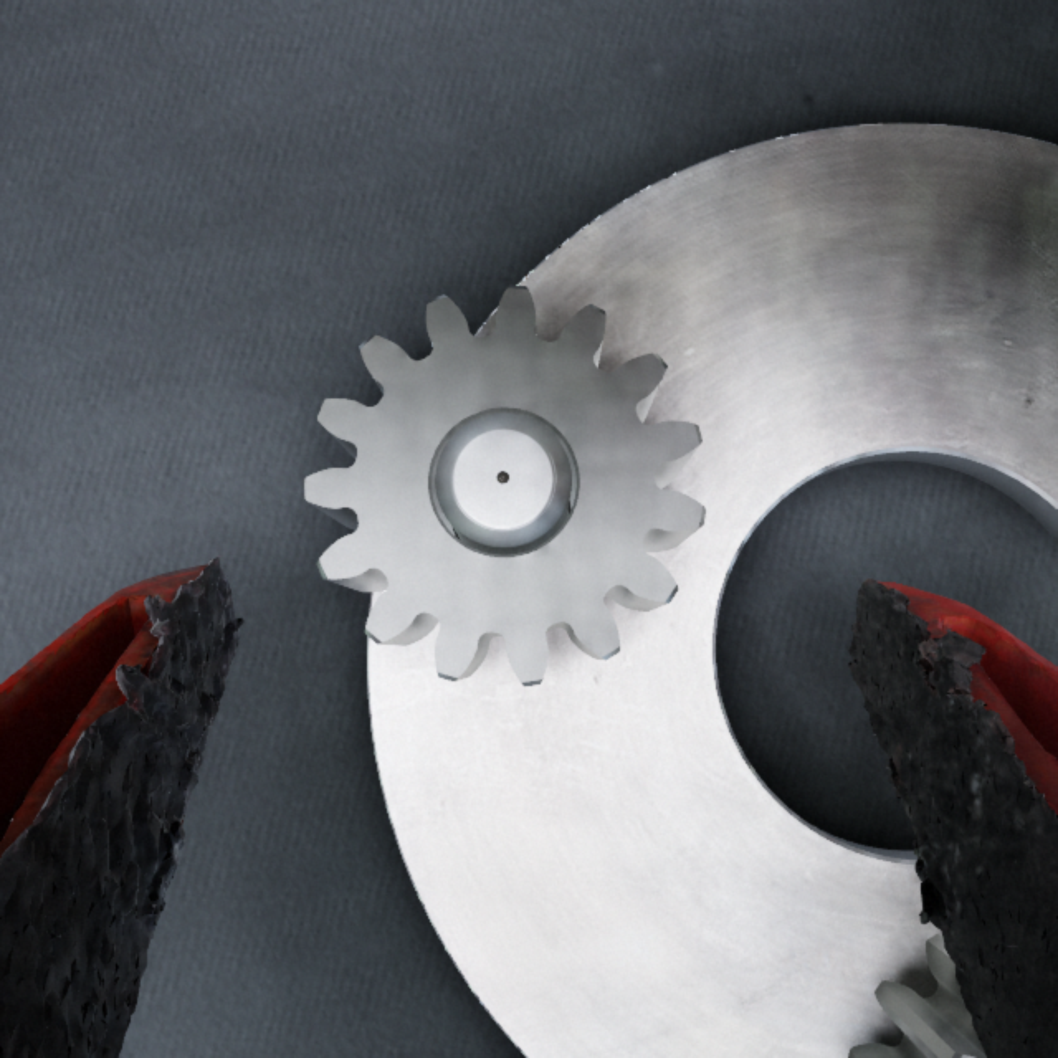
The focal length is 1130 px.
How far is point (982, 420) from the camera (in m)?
0.143
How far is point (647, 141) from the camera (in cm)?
15.6
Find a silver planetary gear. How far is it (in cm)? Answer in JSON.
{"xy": [505, 602], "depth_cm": 11.6}
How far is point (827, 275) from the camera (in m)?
0.145
